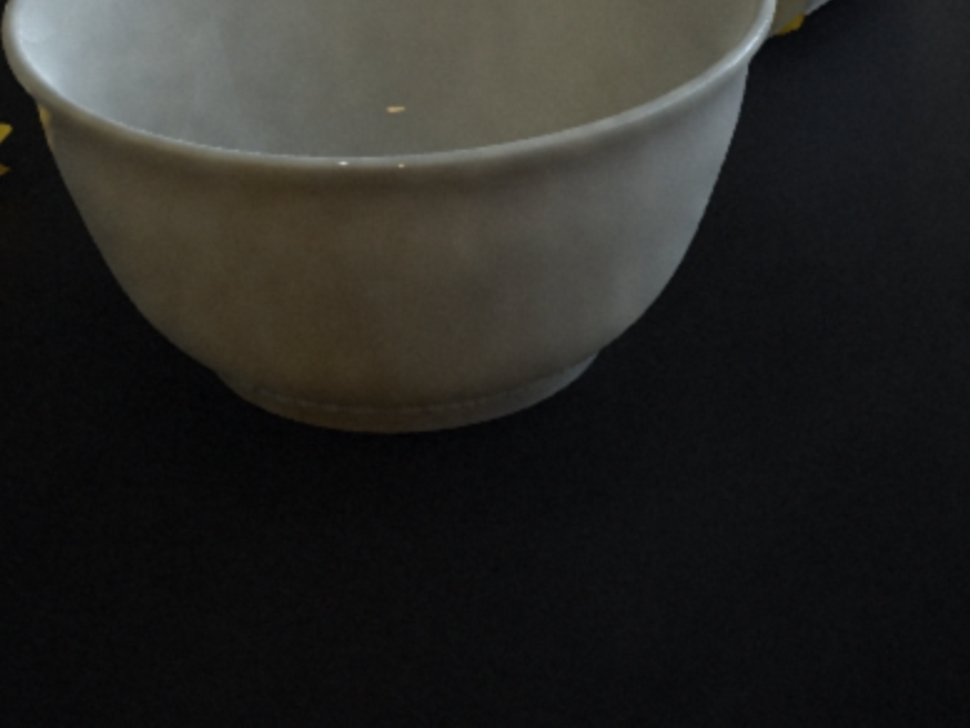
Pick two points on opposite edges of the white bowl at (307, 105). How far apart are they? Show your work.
True span: about 13.8 cm
Edges: (47, 142), (729, 142)
Apparent span = 729 - 47 = 682 px
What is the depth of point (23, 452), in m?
0.686
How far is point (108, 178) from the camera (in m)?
0.650
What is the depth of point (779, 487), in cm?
65.8
